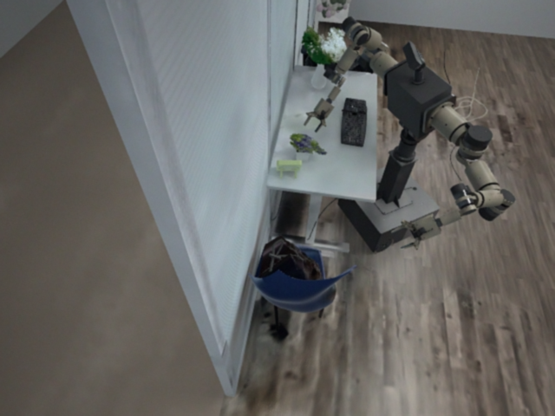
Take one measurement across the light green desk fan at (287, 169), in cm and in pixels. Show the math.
Physical size ≈ 12.9 cm
Endpoints: (276, 169), (299, 169)
Size in pixels = 299 − 276 = 23 px
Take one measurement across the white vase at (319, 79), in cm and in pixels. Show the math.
Physical size ≈ 14.6 cm
Endpoints: (316, 88), (324, 67)
Size in pixels = √((324 − 316)² + (88 − 67)²) = 22 px
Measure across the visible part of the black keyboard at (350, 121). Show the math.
Physical size ≈ 15.8 cm
Endpoints: (341, 121), (366, 123)
Size in pixels = √((366 − 341)² + (123 − 121)²) = 25 px
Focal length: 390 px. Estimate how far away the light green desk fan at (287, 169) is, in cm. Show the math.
Distance = focal length × physical size ÷ size in pixels = 390 × 12.9 ÷ 23 = 218.7 cm
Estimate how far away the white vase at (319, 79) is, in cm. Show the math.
Distance = focal length × physical size ÷ size in pixels = 390 × 14.6 ÷ 22 = 258.8 cm
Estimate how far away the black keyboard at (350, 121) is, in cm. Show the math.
Distance = focal length × physical size ÷ size in pixels = 390 × 15.8 ÷ 25 = 246.5 cm
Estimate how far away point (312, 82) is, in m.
2.655
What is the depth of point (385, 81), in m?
2.093
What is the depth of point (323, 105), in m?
2.173
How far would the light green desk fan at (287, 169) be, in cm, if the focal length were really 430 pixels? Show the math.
Distance = focal length × physical size ÷ size in pixels = 430 × 12.9 ÷ 23 = 241.2 cm
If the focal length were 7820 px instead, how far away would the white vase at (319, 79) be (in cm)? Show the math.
Distance = focal length × physical size ÷ size in pixels = 7820 × 14.6 ÷ 22 = 5189.6 cm
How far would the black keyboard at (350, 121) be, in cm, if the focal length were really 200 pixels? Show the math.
Distance = focal length × physical size ÷ size in pixels = 200 × 15.8 ÷ 25 = 126.4 cm
